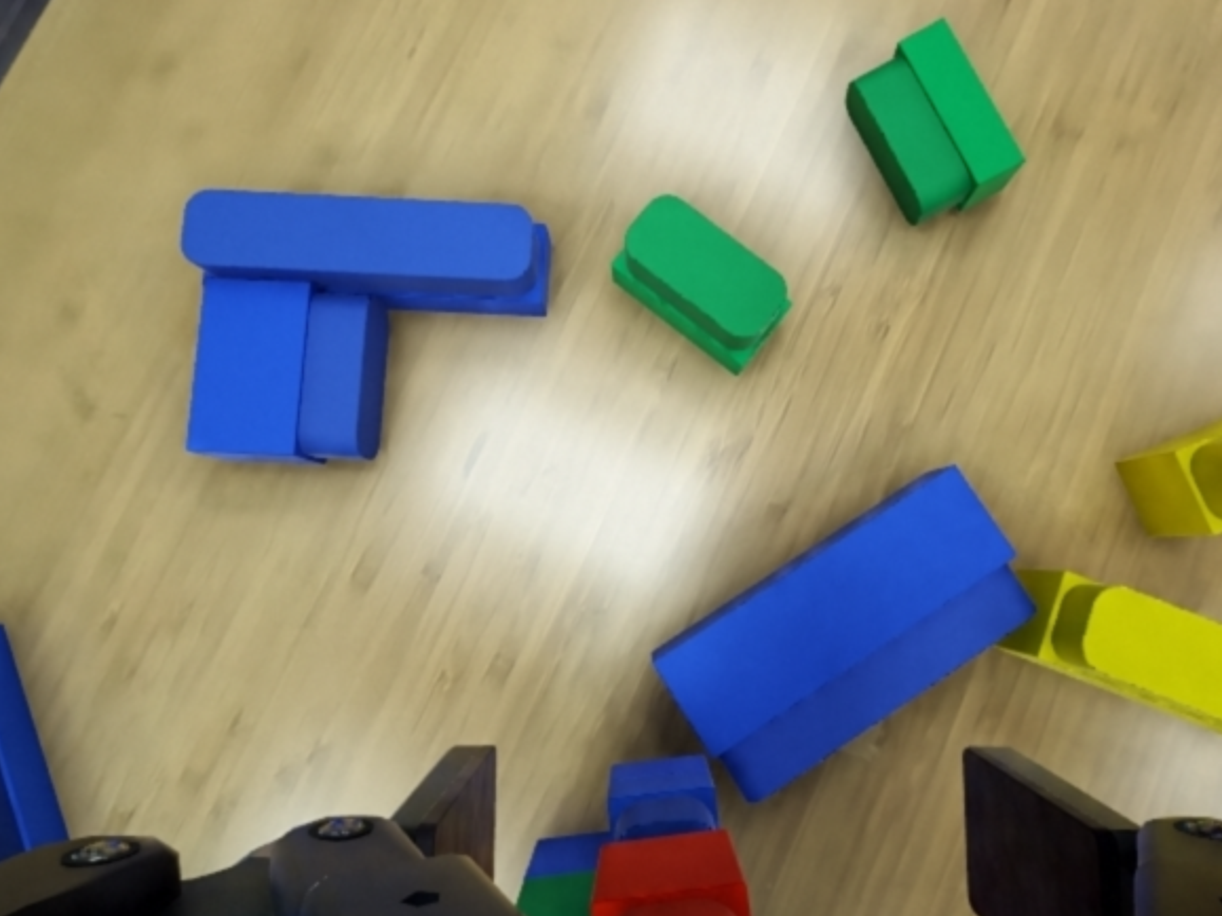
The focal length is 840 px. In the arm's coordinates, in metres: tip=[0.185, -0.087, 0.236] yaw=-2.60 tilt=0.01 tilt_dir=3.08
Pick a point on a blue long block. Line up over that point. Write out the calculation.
Blue long block: pixel (895, 611)
Spot straight below the gripper: (677, 668)
Error right in the picture ≈ 0.075 m
Error up in the picture ≈ 0.019 m
Picture right, in the arm's axes = (cos(yaw), sin(yaw)) = (cos(-2.60), sin(-2.60)) = (-0.857, -0.516)
Picture up, in the arm's axes = (-sin(yaw), cos(yaw)) = (0.516, -0.857)
Move = error right * picture right + error up * picture up = 0.075 * (-0.857, -0.516) + 0.019 * (0.516, -0.857) = (-0.054, -0.055) m
New position = tip + move = (0.185, -0.087) + (-0.054, -0.055) = (0.131, -0.142) m
Length of the move = sqrt((-0.054)^2 + (-0.055)^2) = 0.077 m
Lined up before the move (within 0.02 m)? 0.077 >= 0.02, so no
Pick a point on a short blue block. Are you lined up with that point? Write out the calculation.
Short blue block: pixel (258, 364)
Spot straight below the gripper: (677, 668)
Error right in the picture ≈ -0.148 m
Error up in the picture ≈ 0.105 m
Picture right, in the arm's axes = (cos(yaw), sin(yaw)) = (cos(-2.60), sin(-2.60)) = (-0.857, -0.516)
Picture up, in the arm's axes = (-sin(yaw), cos(yaw)) = (0.516, -0.857)
Move = error right * picture right + error up * picture up = -0.148 * (-0.857, -0.516) + 0.105 * (0.516, -0.857) = (0.181, -0.014) m
New position = tip + move = (0.185, -0.087) + (0.181, -0.014) = (0.366, -0.101) m
Length of the move = sqrt(0.181^2 + (-0.014)^2) = 0.182 m
Lined up (within 0.02 m)? 0.182 >= 0.02, so no
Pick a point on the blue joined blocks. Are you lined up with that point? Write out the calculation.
Blue joined blocks: pixel (216, 237)
Spot straight below the gripper: (677, 668)
Error right in the picture ≈ -0.162 m
Error up in the picture ≈ 0.149 m
Picture right, in the arm's axes = (cos(yaw), sin(yaw)) = (cos(-2.60), sin(-2.60)) = (-0.857, -0.516)
Picture up, in the arm's axes = (-sin(yaw), cos(yaw)) = (0.516, -0.857)
Move = error right * picture right + error up * picture up = -0.162 * (-0.857, -0.516) + 0.149 * (0.516, -0.857) = (0.216, -0.044) m
New position = tip + move = (0.185, -0.087) + (0.216, -0.044) = (0.401, -0.131) m
Length of the move = sqrt(0.216^2 + (-0.044)^2) = 0.220 m
Lined up (within 0.02 m)? 0.220 >= 0.02, so no
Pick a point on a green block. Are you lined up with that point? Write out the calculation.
Green block: pixel (722, 296)
Spot straight below the gripper: (677, 668)
Error right in the picture ≈ 0.016 m
Error up in the picture ≈ 0.128 m
Picture right, in the arm's axes = (cos(yaw), sin(yaw)) = (cos(-2.60), sin(-2.60)) = (-0.857, -0.516)
Picture up, in the arm's axes = (-sin(yaw), cos(yaw)) = (0.516, -0.857)
Move = error right * picture right + error up * picture up = 0.016 * (-0.857, -0.516) + 0.128 * (0.516, -0.857) = (0.052, -0.118) m
New position = tip + move = (0.185, -0.087) + (0.052, -0.118) = (0.237, -0.205) m
Length of the move = sqrt(0.052^2 + (-0.118)^2) = 0.129 m
Lined up (within 0.02 m)? 0.129 >= 0.02, so no
